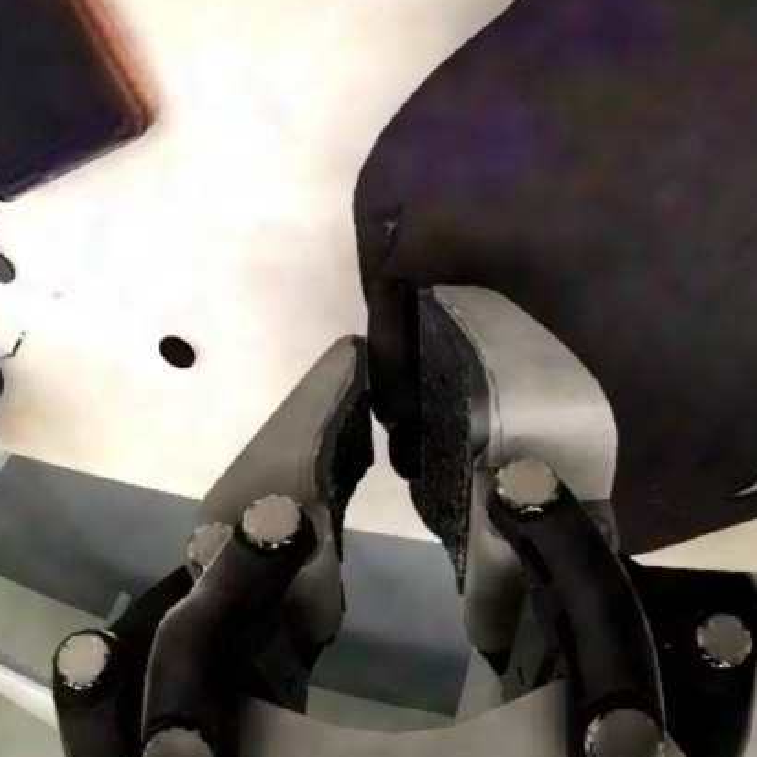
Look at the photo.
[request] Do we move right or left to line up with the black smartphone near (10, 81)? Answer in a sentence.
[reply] With respect to the fingers, the black smartphone near (10, 81) is located on the left.
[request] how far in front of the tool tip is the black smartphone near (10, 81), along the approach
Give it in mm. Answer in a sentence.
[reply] The black smartphone near (10, 81) lies ahead of the gripper tips, along the gripper axis, by 73 mm.
